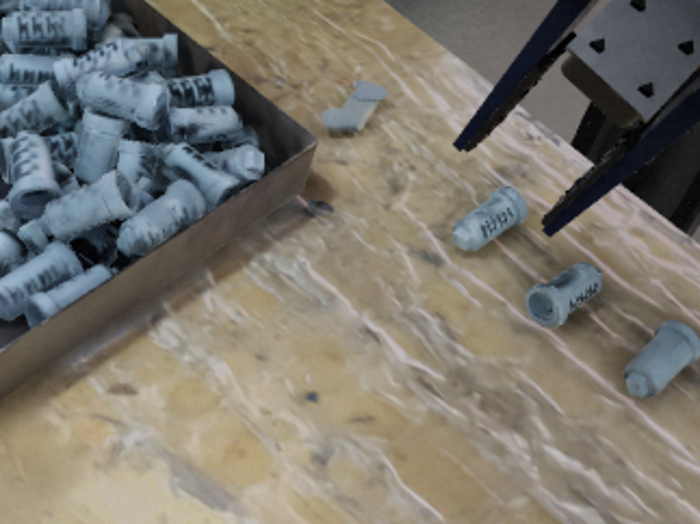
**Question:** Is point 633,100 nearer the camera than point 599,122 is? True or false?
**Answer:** True.

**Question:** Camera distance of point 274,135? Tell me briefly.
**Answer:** 449 mm.

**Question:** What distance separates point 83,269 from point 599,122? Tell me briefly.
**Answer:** My estimate is 735 mm.

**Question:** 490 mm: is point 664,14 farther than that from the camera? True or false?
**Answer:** False.

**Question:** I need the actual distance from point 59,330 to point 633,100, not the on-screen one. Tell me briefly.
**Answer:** About 204 mm.

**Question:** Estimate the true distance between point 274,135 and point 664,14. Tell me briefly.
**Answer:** roughly 208 mm

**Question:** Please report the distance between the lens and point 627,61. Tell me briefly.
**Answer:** Looks like 269 mm.

